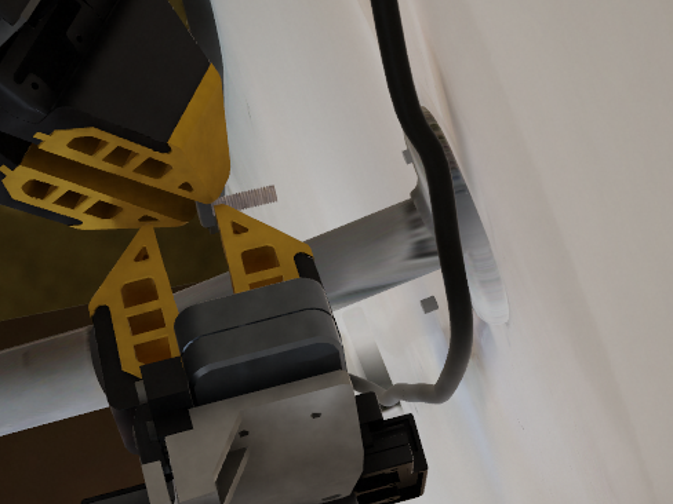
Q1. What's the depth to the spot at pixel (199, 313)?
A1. 0.615 m.

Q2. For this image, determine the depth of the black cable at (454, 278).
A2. 0.733 m.

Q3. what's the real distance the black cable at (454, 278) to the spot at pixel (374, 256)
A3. 0.033 m.

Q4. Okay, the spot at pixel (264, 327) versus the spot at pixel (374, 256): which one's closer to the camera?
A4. The spot at pixel (264, 327).

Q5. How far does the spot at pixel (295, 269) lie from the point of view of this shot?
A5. 0.695 m.

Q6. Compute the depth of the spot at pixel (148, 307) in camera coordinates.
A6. 0.691 m.

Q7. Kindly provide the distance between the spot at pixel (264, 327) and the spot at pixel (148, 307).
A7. 0.089 m.

